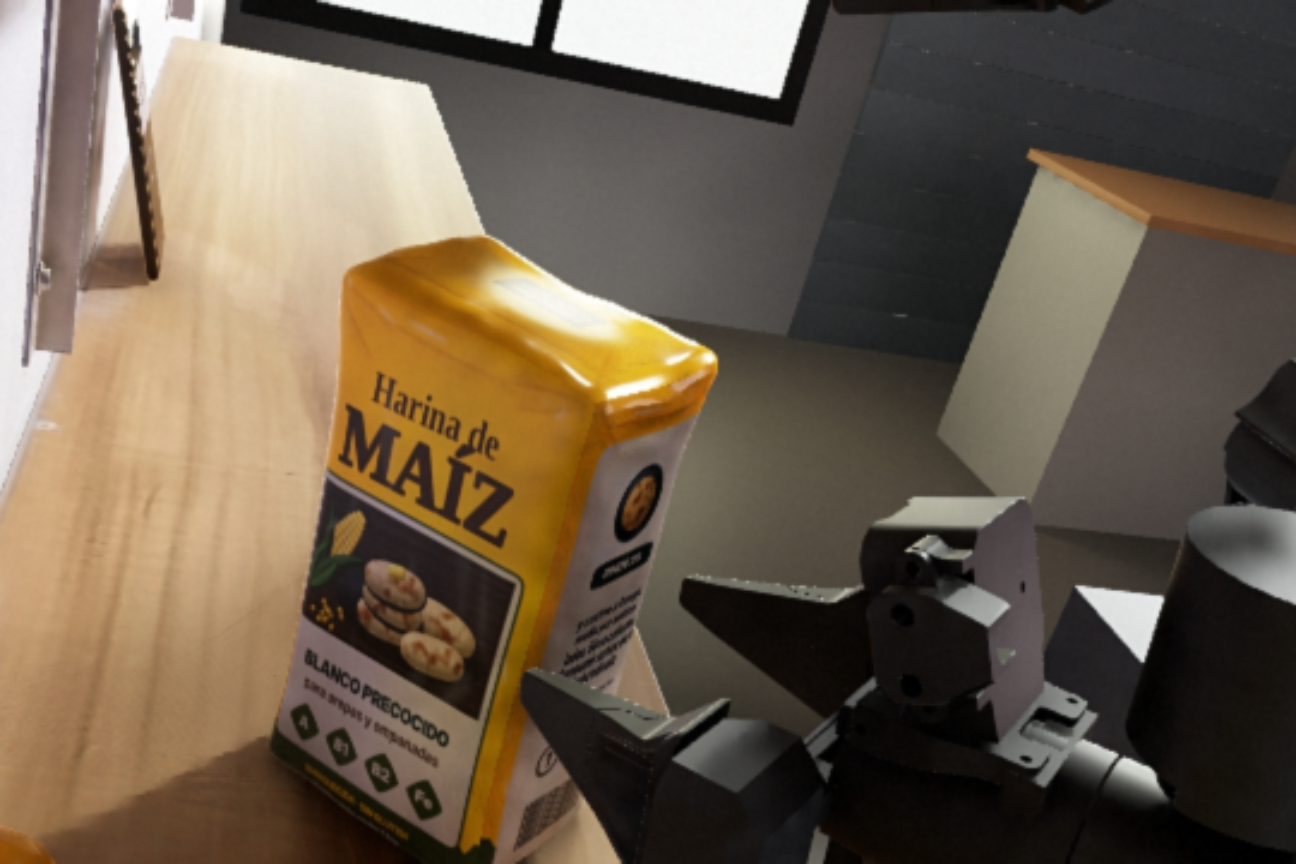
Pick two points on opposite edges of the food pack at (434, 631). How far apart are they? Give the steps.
True size ≈ 20.0 cm
Edges: (374, 830), (546, 271)
Apparent size = √((546 - 374)² + (830 - 271)²) = 585 px
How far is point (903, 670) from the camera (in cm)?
33.8
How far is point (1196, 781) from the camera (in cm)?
31.6
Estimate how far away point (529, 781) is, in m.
0.454
